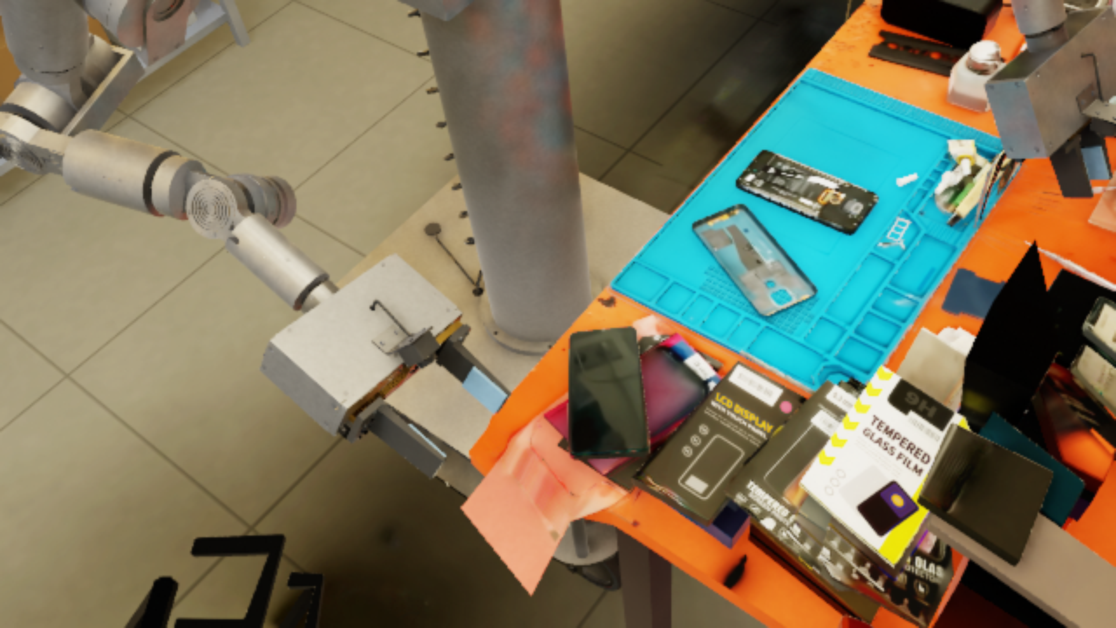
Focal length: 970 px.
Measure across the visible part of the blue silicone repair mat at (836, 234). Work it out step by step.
Physical span ≈ 31.4 cm
Edge pixels: (725, 158), (931, 299)
Span in the image = √((931 - 725)² + (299 - 158)²) = 250 px
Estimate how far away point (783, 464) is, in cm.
87.5
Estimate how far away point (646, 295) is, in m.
1.11
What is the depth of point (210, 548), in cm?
139.2
